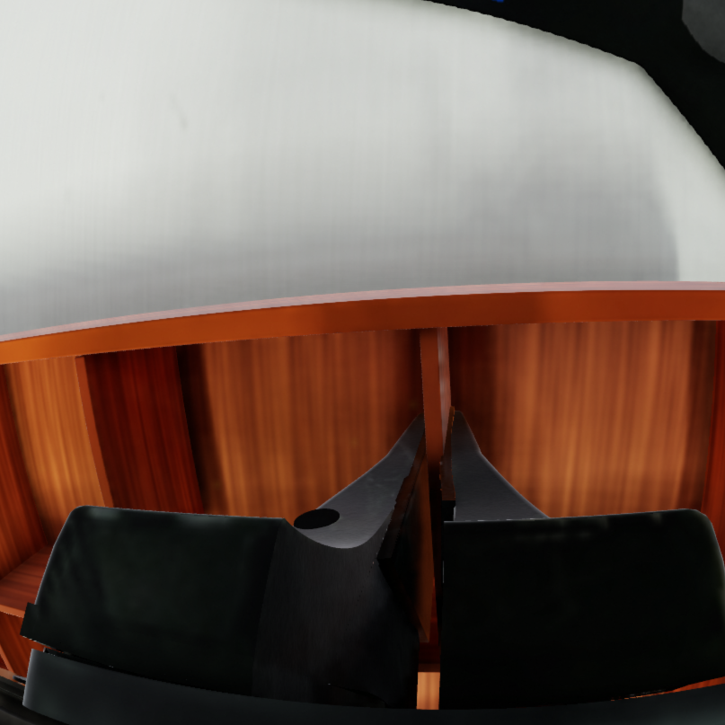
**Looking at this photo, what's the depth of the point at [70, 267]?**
21.4 centimeters

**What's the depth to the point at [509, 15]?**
16.0 centimeters

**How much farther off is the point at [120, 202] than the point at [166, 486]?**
5.2 centimeters

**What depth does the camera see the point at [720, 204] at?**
15.5 centimeters

